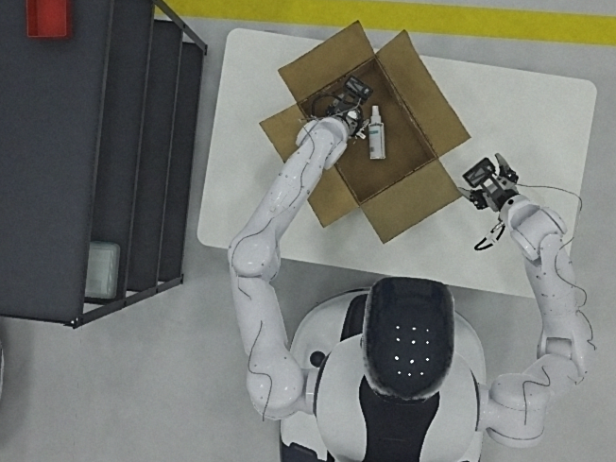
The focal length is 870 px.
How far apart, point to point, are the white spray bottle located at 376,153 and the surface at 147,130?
about 0.73 metres
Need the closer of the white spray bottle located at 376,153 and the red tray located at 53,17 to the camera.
the red tray
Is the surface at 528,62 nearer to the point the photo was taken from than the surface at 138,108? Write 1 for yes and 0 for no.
0
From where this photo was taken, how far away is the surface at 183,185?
about 2.93 metres
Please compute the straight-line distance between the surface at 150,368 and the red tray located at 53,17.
about 1.43 metres
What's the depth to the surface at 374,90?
about 2.31 metres
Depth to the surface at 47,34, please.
about 1.90 metres
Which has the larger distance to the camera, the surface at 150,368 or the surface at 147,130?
the surface at 150,368
